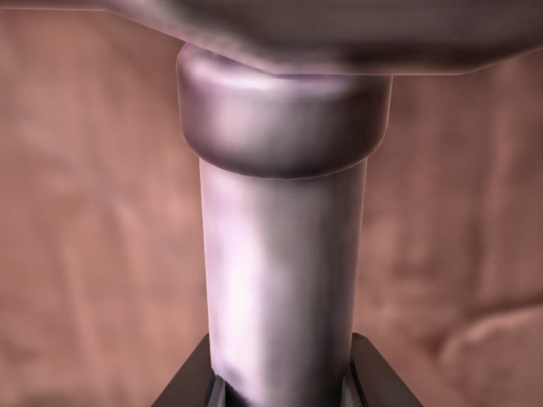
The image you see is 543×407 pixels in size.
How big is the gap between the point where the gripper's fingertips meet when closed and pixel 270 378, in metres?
0.025

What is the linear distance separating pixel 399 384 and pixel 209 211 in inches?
1.35

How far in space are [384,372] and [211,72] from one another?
4.9 cm

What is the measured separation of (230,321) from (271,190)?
2.0 cm

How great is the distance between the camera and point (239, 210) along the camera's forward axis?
68 millimetres

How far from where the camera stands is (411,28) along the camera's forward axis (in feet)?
0.171

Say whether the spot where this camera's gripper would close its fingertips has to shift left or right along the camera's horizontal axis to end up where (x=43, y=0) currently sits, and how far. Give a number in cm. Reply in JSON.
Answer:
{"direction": "left", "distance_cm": 2.0}

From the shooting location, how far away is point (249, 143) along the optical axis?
0.202ft

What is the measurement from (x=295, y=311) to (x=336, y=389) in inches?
0.67

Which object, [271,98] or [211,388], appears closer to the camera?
[271,98]

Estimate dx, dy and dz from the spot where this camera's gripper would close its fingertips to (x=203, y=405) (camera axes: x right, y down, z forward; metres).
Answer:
(-0.009, -0.002, -0.027)

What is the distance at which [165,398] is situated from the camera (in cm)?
7.8

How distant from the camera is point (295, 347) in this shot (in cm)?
7.6

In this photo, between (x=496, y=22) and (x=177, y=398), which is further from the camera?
(x=177, y=398)

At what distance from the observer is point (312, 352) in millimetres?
77

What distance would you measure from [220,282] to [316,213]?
1.5cm

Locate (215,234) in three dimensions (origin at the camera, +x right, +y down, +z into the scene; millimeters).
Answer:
(-6, 3, 73)

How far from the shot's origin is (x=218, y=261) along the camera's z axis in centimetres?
7.4

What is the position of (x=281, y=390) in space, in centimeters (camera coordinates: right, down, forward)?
(0.1, 2.3, 8.0)

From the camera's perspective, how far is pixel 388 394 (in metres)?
0.080

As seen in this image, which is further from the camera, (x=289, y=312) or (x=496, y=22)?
(x=289, y=312)

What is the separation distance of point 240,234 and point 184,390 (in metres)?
0.024

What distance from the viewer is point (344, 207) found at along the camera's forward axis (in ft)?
0.228

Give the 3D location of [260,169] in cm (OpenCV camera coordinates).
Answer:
(-0.1, -0.3, 6.3)
